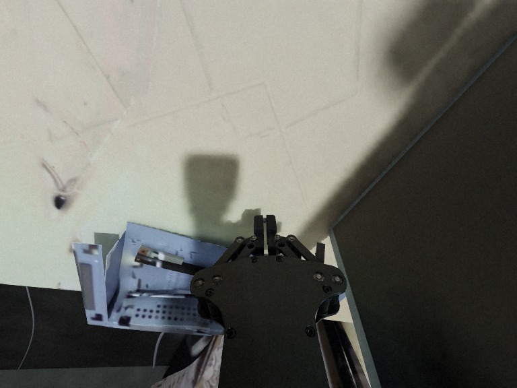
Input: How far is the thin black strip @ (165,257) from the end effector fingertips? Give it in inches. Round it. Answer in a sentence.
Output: The thin black strip @ (165,257) lies roughly 5 in from the fingertips.
